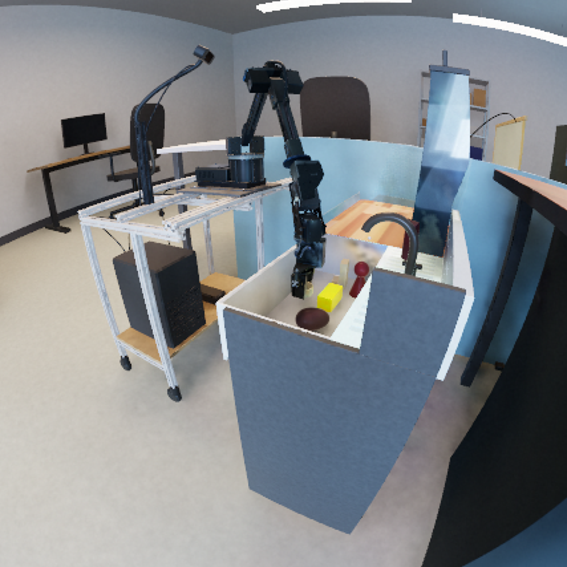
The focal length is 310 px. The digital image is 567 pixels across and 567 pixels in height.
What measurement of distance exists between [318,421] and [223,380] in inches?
25.90

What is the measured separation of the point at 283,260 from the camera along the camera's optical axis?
56.9 cm

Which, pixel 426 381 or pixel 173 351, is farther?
pixel 173 351

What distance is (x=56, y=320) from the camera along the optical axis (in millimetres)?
1282

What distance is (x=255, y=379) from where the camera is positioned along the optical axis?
0.44 meters

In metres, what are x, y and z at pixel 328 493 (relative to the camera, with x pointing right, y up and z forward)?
(0.090, -0.390, 0.492)

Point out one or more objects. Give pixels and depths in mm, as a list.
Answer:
- yellow block (331, 292): 573 mm
- dark brown egg (307, 315): 495 mm

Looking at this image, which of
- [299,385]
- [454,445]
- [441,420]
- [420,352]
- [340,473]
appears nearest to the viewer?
[420,352]

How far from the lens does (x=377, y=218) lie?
16.92 inches

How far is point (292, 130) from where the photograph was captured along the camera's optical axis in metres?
0.51

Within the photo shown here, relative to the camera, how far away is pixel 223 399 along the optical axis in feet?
3.06

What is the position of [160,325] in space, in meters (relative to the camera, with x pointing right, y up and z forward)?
(-0.321, -0.110, 0.767)

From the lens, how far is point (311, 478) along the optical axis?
0.49 m

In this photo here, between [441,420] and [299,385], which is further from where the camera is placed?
[441,420]

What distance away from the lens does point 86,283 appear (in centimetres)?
163.3

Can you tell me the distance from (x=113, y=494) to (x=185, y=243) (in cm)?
139.8

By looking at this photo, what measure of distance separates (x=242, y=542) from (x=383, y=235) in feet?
2.51

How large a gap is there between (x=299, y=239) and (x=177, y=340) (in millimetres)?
554
